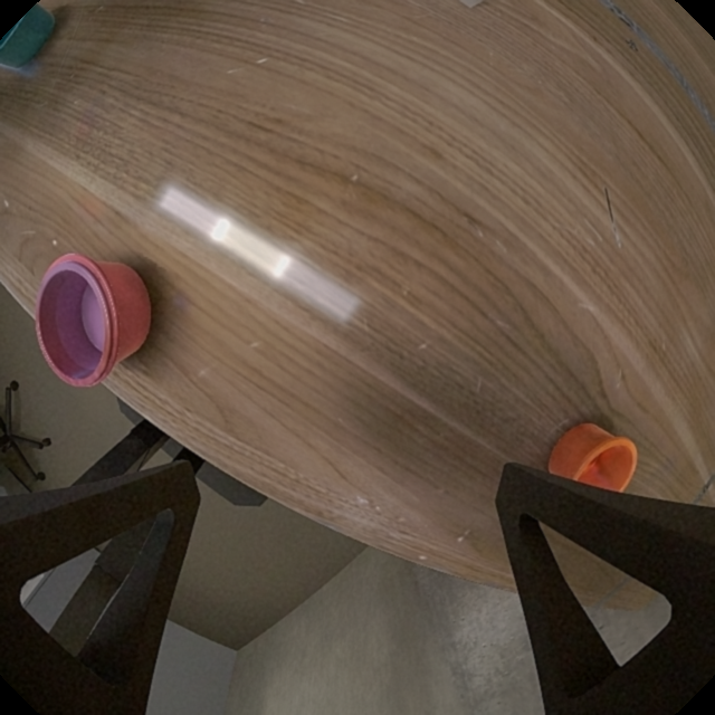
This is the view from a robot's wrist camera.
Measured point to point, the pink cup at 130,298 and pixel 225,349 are 6cm apart.
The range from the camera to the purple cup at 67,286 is 13cm.
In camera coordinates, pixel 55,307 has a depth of 13cm.
